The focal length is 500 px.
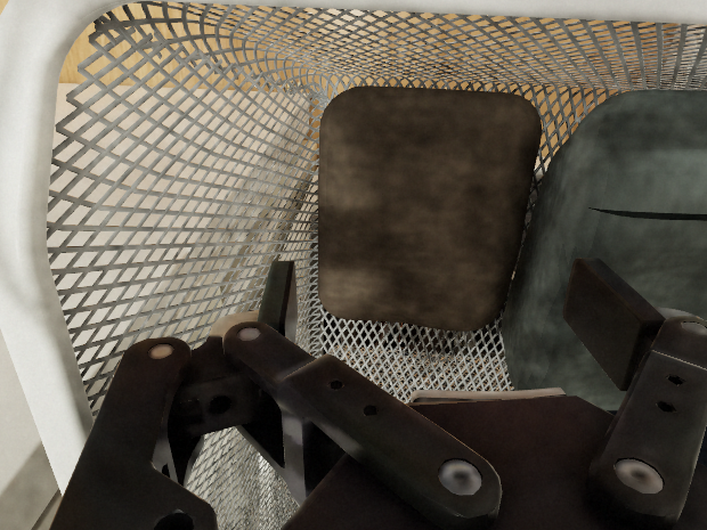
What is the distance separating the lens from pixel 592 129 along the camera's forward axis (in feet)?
0.561

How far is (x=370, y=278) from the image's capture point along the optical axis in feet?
0.730

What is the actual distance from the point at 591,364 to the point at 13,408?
0.273 meters

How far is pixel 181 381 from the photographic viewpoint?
101 millimetres

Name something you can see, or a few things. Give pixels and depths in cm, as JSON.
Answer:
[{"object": "brown folded cloth", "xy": [463, 205], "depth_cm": 20.0}]

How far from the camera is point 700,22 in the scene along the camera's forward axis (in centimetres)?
9.2

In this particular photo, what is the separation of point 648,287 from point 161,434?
0.171m

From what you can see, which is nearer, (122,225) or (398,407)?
(398,407)

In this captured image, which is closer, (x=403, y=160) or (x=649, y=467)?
(x=649, y=467)

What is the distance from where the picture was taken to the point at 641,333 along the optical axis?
123 mm

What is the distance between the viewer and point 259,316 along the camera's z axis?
121 millimetres

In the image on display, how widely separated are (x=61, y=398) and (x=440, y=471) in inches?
3.42

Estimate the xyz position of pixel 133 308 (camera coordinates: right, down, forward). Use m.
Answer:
(-0.148, 0.029, 0.327)

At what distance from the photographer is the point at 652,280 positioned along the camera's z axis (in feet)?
0.594

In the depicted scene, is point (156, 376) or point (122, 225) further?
point (122, 225)

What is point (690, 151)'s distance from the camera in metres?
0.160

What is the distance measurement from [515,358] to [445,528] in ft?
0.518

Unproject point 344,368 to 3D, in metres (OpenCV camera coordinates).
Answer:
(-0.002, 0.020, 0.093)
